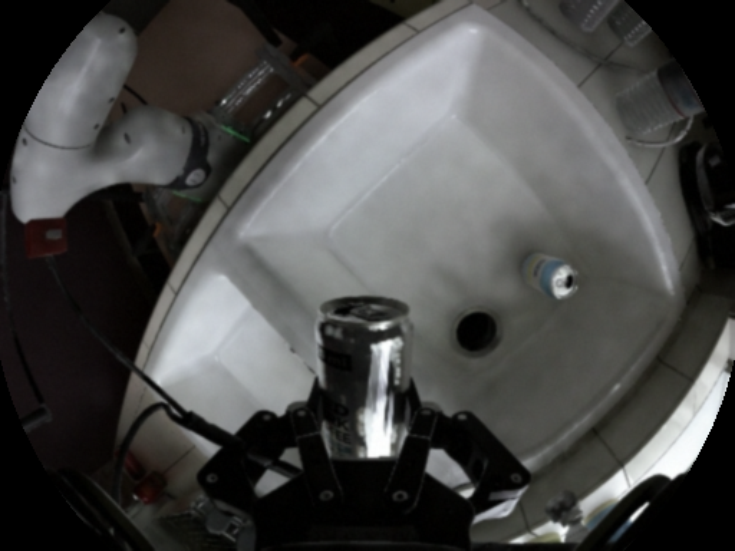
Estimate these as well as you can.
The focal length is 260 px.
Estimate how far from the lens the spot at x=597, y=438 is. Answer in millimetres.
That's 217 millimetres.
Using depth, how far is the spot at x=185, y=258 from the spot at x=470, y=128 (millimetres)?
My estimate is 525 millimetres.
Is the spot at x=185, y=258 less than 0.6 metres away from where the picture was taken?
yes
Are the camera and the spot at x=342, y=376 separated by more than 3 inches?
yes
